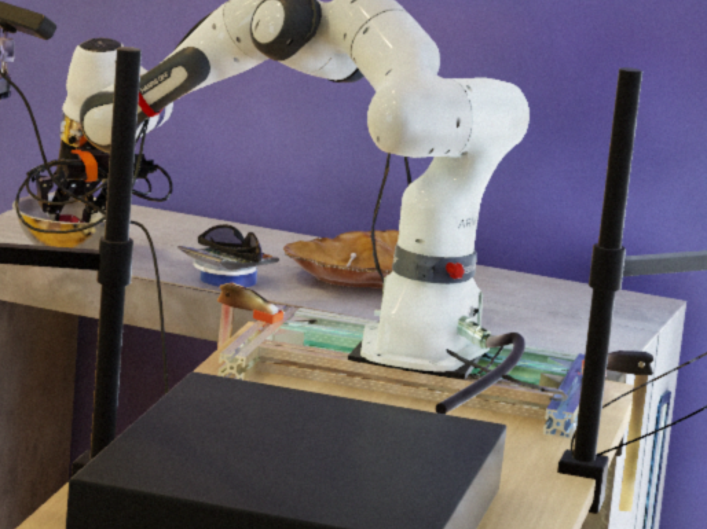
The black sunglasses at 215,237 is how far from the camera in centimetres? about 408 cm
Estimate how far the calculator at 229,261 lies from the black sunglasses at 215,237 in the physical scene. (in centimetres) about 13 cm
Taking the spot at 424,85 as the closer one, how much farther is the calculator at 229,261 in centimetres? about 53 cm
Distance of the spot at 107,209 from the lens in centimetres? about 295 cm
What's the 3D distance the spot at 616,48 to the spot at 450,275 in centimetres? about 84 cm
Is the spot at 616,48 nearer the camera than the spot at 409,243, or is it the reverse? the spot at 409,243
